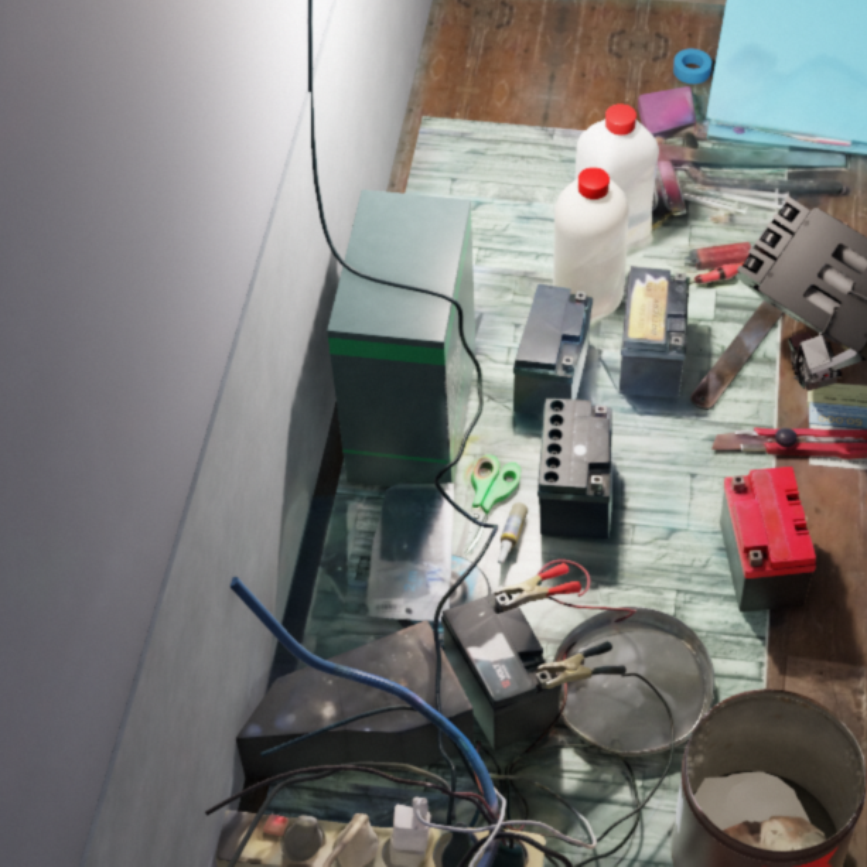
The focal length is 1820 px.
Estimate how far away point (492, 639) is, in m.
1.712
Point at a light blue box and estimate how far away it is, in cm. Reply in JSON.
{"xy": [785, 10], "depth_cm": 227.8}
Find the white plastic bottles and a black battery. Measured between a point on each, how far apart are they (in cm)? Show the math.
White plastic bottles: pixel (593, 225), depth ≈ 195.6 cm
Black battery: pixel (488, 675), depth ≈ 168.6 cm
Difference across the image ≈ 44.3 cm
Depth difference = 195.6 - 168.6 = 27.0 cm
Straight-line distance = √(difference across the image² + depth difference²) = √(44.3² + 27.0²) = 51.9 cm
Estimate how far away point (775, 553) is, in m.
1.778
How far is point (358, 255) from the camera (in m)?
1.806
